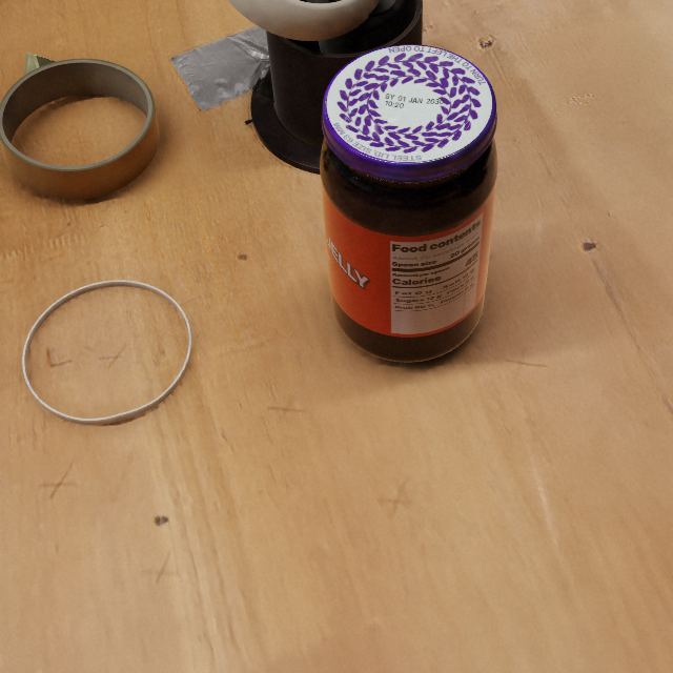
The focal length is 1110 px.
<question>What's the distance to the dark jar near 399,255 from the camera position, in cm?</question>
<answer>Roughly 43.7 cm</answer>
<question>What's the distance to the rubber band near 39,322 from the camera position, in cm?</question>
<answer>Roughly 52.7 cm</answer>
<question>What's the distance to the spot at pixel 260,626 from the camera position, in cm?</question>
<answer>Roughly 44.0 cm</answer>
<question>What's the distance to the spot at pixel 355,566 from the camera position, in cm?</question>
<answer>Roughly 45.2 cm</answer>
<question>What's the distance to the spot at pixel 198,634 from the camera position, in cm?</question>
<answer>Roughly 44.0 cm</answer>
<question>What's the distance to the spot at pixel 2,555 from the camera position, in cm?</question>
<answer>Roughly 46.4 cm</answer>
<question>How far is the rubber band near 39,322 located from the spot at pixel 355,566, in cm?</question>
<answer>Roughly 19.5 cm</answer>
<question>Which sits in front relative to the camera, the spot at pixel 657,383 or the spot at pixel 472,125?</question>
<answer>The spot at pixel 472,125</answer>
